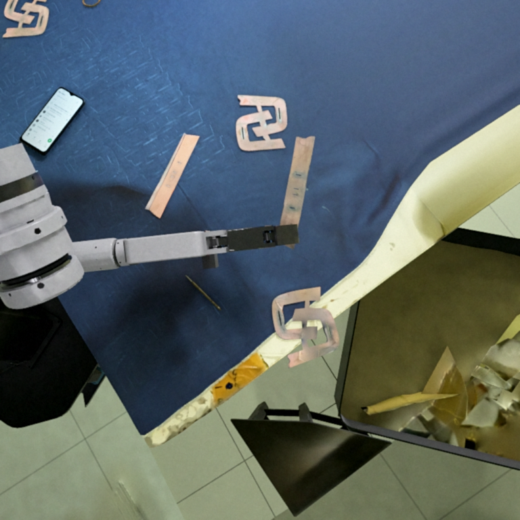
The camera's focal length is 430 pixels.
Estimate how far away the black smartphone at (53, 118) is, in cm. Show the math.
Physical size ≈ 15.9 cm
Endpoints: (31, 148), (73, 92)
Size in the image = √((73 - 31)² + (148 - 92)²) = 70 px
Depth = focal length · physical size / size in the image = 430 · 15.9 / 70 = 97.7 cm
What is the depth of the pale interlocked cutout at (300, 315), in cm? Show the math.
Physical size ≈ 13.5 cm
Endpoints: (292, 291), (316, 358)
Size in the image = √((316 - 292)² + (358 - 291)²) = 71 px
Depth = focal length · physical size / size in the image = 430 · 13.5 / 71 = 81.8 cm
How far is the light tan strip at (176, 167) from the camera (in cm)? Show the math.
Physical size ≈ 19.2 cm
Endpoints: (154, 214), (192, 135)
Size in the image = √((192 - 154)² + (214 - 135)²) = 88 px
Depth = focal length · physical size / size in the image = 430 · 19.2 / 88 = 93.8 cm
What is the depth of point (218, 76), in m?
0.97
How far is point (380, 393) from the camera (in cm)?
116.3
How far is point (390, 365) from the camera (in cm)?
118.3
